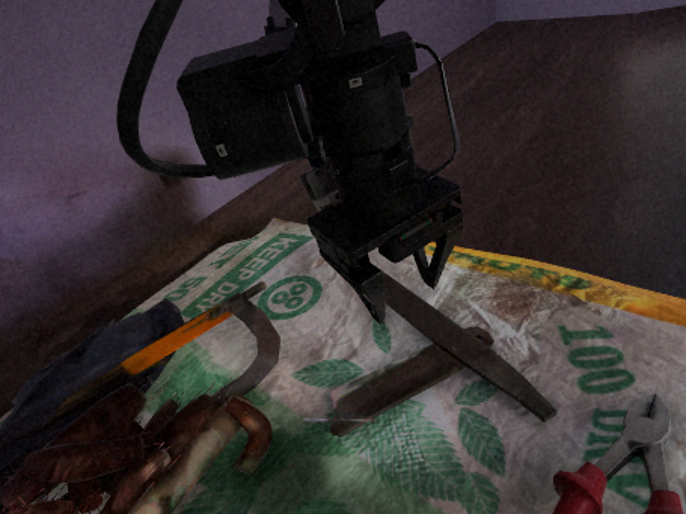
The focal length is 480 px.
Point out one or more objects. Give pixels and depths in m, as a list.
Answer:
- hacksaw (266, 330): 0.434 m
- red handled cutting pliers (647, 431): 0.270 m
- short flat metal bar (397, 385): 0.356 m
- long flat file (462, 350): 0.357 m

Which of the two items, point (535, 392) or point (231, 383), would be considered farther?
point (231, 383)

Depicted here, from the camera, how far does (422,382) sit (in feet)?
1.155

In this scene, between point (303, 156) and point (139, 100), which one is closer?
point (139, 100)

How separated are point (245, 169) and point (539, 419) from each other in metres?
0.251

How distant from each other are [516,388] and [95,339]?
1.282 feet

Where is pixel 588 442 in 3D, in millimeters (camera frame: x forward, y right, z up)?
(291, 153, -115)

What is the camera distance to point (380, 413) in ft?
1.133

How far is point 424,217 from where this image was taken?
0.340 meters

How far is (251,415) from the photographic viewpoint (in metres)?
0.347

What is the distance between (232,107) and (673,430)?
0.322 metres

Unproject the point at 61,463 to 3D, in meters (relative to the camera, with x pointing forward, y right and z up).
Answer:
(0.327, -0.185, -0.136)

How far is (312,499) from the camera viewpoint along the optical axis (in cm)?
31.2

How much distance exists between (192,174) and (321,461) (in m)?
0.215

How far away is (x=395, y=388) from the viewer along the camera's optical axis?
35.4cm

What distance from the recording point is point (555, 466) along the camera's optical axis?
0.286 metres

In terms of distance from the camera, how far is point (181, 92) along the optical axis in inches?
10.92

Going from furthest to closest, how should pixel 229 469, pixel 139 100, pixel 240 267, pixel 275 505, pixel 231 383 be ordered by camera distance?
pixel 240 267, pixel 231 383, pixel 229 469, pixel 275 505, pixel 139 100
